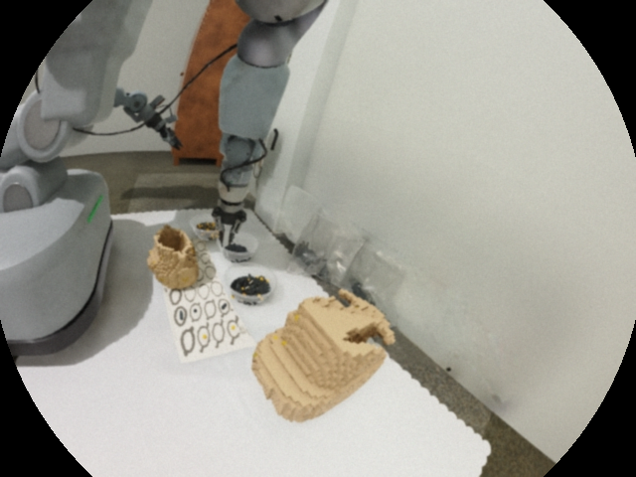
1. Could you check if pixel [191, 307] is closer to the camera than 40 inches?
yes
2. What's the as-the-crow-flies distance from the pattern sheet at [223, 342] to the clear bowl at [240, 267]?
9.4 inches
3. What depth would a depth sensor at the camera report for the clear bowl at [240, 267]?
24.7 inches
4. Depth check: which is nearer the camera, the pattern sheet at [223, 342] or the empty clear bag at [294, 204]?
the pattern sheet
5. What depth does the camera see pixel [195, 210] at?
37.6 inches
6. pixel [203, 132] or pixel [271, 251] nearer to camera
pixel [271, 251]
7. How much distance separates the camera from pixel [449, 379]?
18.6 inches
